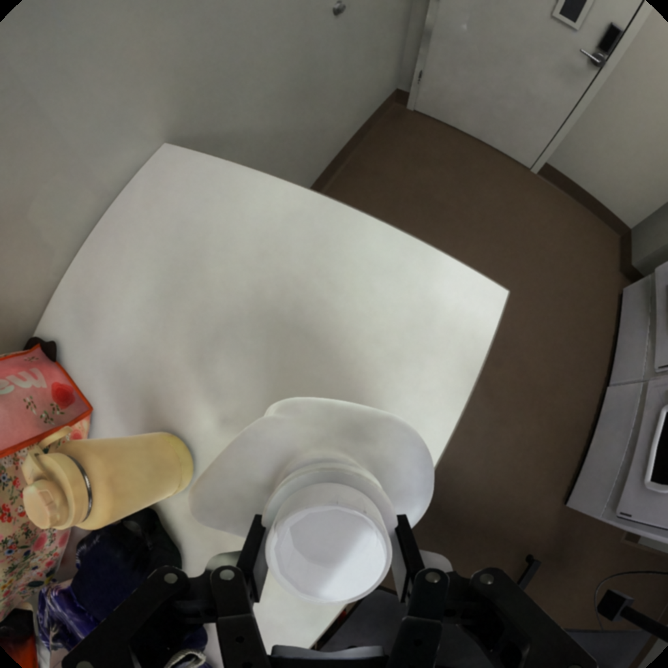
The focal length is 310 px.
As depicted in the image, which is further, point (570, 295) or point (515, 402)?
point (570, 295)

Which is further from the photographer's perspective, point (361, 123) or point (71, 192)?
point (361, 123)

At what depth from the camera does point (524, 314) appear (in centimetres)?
141.6

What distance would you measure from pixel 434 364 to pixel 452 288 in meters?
0.123

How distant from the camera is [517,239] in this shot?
1.518 m

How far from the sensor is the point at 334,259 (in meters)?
0.464

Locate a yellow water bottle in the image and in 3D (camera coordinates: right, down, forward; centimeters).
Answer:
(112,484), at (-20.0, 13.6, 21.3)

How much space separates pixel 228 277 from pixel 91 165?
1.238ft

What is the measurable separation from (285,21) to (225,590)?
1.074 m

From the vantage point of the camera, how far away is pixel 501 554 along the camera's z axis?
3.737 feet

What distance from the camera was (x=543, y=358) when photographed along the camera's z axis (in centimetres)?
136.4

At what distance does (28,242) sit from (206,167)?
37.3 cm

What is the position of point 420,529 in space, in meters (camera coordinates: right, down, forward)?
(0.388, 0.876, 1.189)

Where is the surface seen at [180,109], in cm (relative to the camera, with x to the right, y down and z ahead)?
(-34.2, -49.9, 51.9)

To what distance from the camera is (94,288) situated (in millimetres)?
457

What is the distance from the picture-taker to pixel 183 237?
0.476 m

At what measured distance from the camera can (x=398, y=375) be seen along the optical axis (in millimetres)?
425

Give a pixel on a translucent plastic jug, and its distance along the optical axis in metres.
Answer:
[368, 459], 0.154 metres

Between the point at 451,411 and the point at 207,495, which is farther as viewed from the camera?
the point at 451,411
